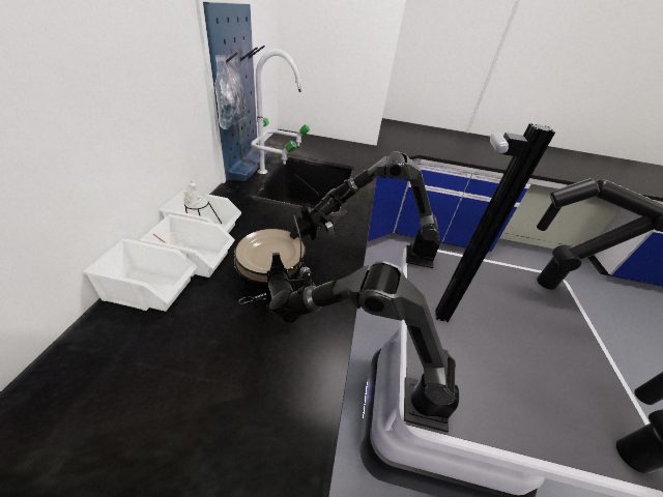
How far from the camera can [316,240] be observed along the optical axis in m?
1.227

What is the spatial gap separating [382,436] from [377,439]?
45mm

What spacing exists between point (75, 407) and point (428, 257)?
1134 mm

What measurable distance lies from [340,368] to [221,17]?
135.5cm

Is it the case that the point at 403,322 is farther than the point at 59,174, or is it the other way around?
the point at 403,322

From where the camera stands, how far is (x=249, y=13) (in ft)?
4.536

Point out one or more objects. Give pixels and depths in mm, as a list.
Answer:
- clear glass flask (192, 200): 1083 mm
- empty white bin (116, 278): 819 mm

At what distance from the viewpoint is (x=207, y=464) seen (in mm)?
618

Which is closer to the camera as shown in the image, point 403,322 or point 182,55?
point 403,322

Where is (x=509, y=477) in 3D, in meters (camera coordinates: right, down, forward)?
(0.623, 0.805, 1.060)

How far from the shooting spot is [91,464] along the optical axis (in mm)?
598

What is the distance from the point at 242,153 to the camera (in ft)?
5.310

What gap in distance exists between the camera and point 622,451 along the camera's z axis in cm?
71.5

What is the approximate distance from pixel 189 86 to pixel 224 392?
41.56 inches

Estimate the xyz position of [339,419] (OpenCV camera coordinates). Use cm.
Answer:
(1.8, 40.4, 71.1)

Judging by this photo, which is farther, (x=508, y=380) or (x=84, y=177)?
(x=508, y=380)

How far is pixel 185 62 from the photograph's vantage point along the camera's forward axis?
107.0 cm

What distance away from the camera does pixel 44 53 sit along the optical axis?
63.1 centimetres
